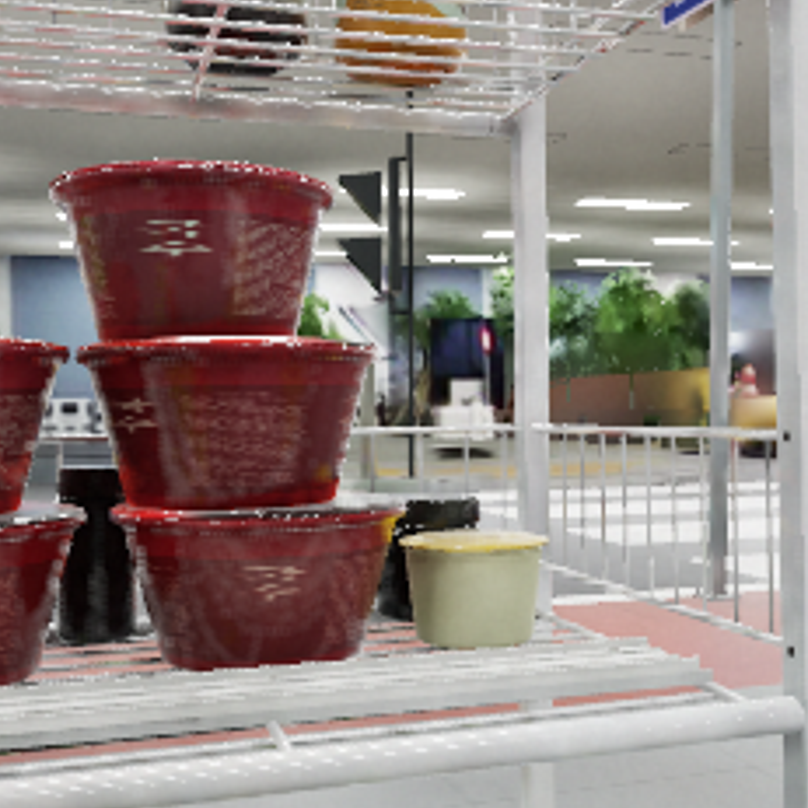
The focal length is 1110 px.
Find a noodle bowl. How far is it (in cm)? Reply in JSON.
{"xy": [211, 564], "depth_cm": 42.7}
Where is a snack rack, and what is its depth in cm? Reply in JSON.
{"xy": [792, 61], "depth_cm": 38.2}
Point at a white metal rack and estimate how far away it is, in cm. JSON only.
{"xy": [470, 669], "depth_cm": 41.5}
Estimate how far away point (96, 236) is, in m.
0.428
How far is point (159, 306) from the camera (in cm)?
42.5
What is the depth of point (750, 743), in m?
1.582
